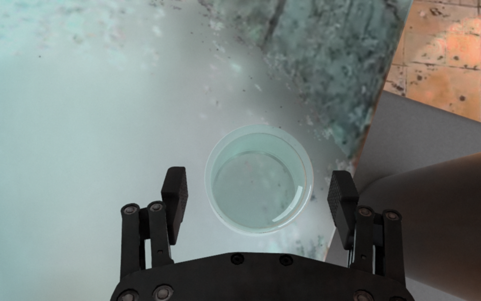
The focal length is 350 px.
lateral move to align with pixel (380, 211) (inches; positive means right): 7.4
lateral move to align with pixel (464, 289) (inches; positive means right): 8.2
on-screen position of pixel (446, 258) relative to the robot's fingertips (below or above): below
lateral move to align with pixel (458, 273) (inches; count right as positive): 7.8
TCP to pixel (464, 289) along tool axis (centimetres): 8.3
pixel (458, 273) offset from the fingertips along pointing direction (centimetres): 8.5
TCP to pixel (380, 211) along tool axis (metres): 0.241
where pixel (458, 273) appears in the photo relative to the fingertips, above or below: below
